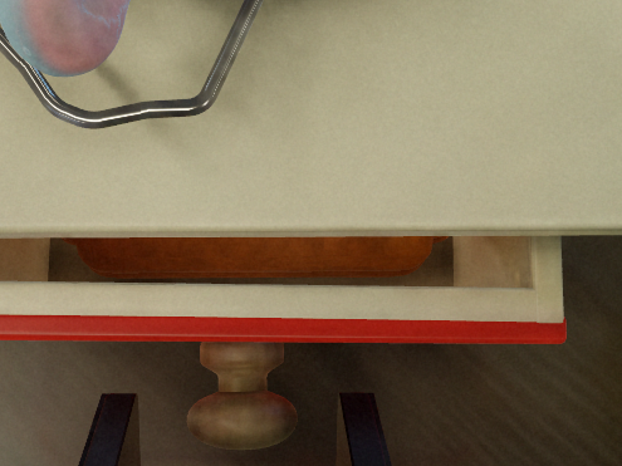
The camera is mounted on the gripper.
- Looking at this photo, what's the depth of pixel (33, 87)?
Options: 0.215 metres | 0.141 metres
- 0.141 metres
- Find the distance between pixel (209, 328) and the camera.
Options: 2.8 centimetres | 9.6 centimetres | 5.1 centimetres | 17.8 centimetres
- 17.8 centimetres
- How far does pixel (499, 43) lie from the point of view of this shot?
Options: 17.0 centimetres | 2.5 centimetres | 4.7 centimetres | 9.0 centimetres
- 17.0 centimetres
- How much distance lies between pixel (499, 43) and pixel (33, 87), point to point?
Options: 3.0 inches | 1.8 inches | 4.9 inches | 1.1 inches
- 3.0 inches
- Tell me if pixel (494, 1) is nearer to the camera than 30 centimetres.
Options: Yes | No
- Yes
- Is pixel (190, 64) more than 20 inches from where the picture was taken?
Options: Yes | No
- No
